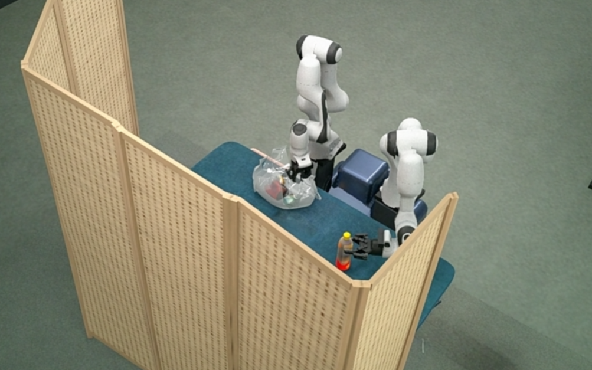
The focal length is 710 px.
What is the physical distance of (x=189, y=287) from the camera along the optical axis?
2.694 meters

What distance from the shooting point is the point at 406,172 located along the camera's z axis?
292.8cm

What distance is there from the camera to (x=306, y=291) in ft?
7.084

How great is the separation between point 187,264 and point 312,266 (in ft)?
2.260

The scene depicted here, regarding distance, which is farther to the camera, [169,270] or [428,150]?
[428,150]

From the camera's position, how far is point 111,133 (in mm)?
2422

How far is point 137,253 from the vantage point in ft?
9.141

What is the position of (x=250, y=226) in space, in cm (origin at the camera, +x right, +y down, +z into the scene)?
(-13.9, 12.7, 218.9)

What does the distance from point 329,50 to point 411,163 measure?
68.2cm

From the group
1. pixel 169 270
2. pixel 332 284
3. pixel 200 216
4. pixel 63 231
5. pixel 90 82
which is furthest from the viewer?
pixel 90 82

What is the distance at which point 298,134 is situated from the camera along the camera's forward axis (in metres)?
3.310

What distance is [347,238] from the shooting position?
3.108 meters

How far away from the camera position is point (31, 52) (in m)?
2.616

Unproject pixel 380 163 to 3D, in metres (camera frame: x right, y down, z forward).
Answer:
(0.443, -0.114, 3.723)

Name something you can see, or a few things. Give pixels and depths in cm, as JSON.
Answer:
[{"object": "bottle", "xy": [343, 258], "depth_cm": 318.0}, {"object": "clear plastic bag", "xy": [265, 176], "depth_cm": 345.4}, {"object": "folding screen", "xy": [226, 301], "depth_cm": 253.4}]

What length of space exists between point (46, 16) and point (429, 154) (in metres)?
1.638

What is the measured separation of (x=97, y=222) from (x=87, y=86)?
0.813 meters

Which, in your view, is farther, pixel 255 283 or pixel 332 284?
pixel 255 283
